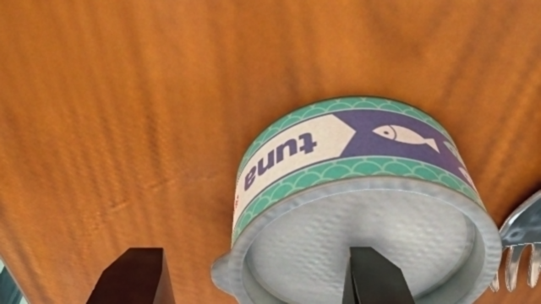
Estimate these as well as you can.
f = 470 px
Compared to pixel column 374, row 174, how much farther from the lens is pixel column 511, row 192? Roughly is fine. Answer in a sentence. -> The distance from the camera to pixel column 511, row 192 minus the distance to pixel column 374, row 174 comes out to 2 inches.
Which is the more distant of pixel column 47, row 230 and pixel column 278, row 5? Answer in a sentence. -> Looking at pixel column 47, row 230 and pixel column 278, row 5, the one further back is pixel column 47, row 230.
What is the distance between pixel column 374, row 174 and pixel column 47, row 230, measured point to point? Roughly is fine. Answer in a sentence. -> The distance from pixel column 374, row 174 to pixel column 47, row 230 is 4 inches.
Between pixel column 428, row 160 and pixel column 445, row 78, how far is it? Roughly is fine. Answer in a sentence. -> The Euclidean distance from pixel column 445, row 78 to pixel column 428, row 160 measures 1 inch.
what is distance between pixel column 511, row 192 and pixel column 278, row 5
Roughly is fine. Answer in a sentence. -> Pixel column 511, row 192 and pixel column 278, row 5 sit about 4 inches from each other.
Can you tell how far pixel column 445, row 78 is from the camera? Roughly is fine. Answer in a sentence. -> The image puts pixel column 445, row 78 at a depth of 5 inches.
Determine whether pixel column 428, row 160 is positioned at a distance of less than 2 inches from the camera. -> no
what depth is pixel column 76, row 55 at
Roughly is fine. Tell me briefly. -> The scene depth at pixel column 76, row 55 is 4 inches.
